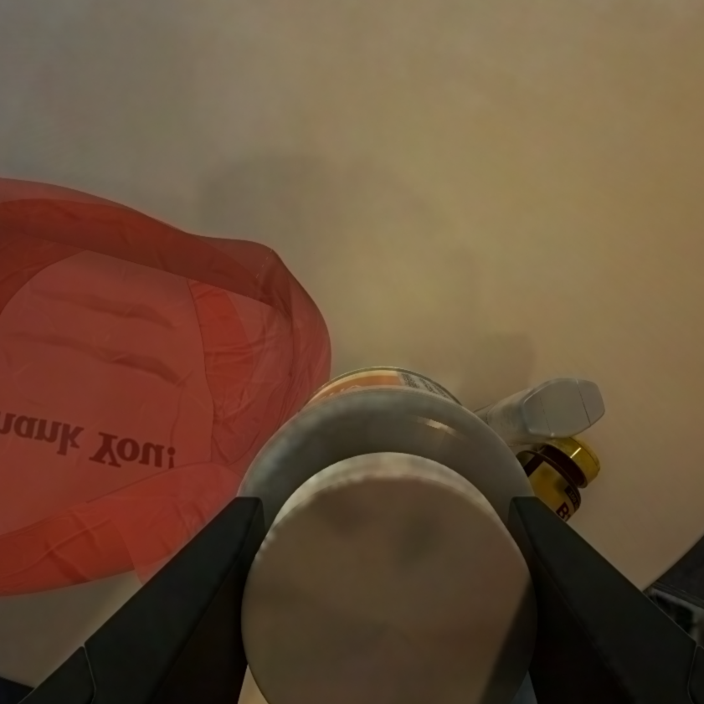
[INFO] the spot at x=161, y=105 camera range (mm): 439
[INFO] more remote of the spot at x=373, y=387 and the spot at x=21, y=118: spot at x=21, y=118
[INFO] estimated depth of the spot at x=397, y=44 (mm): 480
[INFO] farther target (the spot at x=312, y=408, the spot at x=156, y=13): spot at x=156, y=13
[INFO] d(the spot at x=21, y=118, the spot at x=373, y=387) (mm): 412
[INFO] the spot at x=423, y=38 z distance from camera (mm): 485
